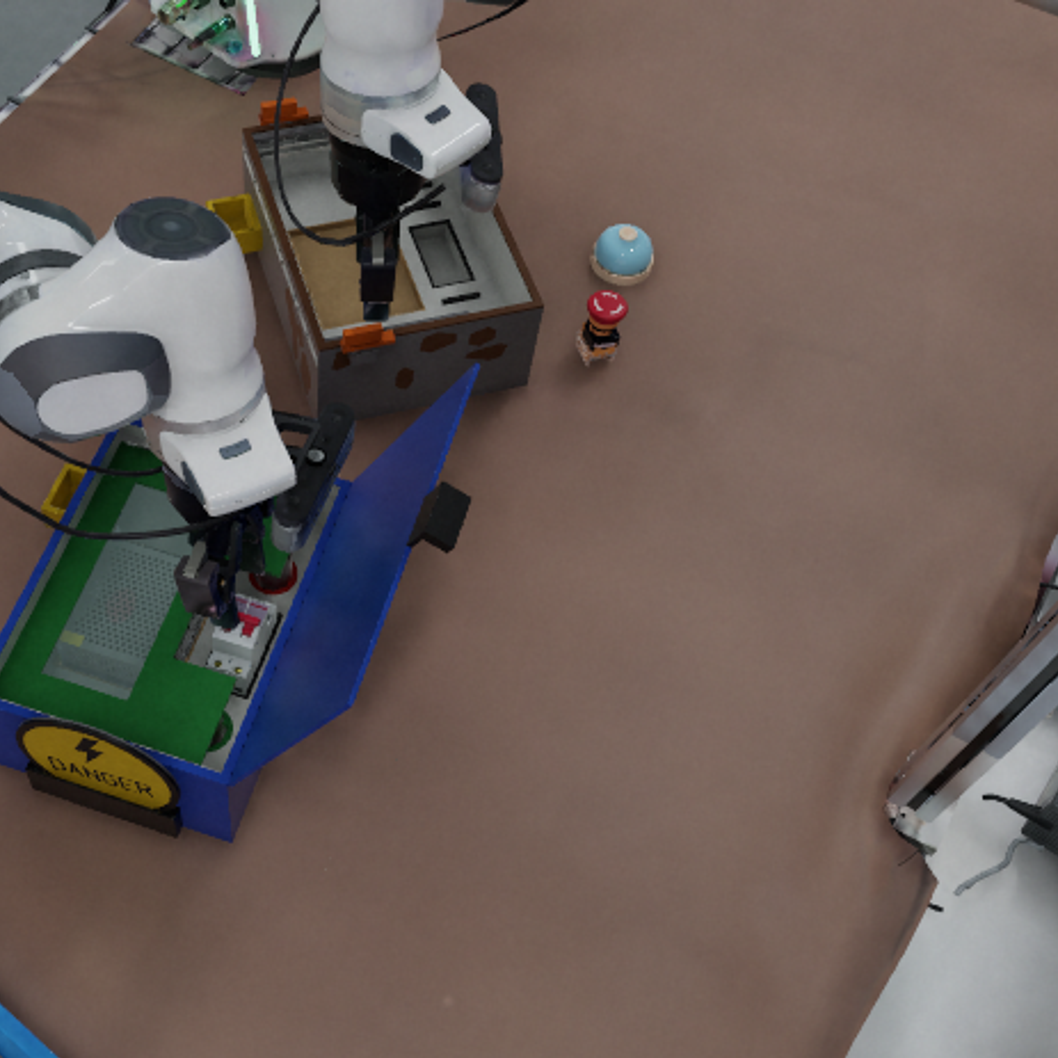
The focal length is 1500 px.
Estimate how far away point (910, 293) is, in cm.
160.0
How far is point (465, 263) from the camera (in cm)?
153.9
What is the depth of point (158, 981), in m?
1.19
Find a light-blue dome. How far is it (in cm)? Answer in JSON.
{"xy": [618, 252], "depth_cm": 157.3}
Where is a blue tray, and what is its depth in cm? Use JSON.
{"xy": [17, 1045], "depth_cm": 113.0}
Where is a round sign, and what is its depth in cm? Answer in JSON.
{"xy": [113, 766], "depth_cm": 118.1}
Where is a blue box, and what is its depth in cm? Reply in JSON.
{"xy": [325, 668], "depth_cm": 106.1}
